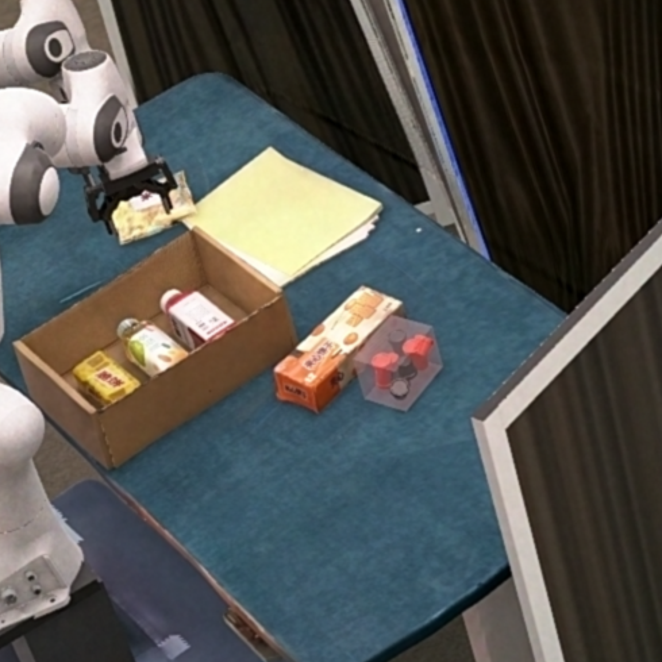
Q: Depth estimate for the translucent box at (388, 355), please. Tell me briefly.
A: Roughly 4.11m.
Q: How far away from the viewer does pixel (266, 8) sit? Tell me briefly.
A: Roughly 5.06m.
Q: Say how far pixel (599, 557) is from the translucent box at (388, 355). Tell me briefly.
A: It's about 1.29m.
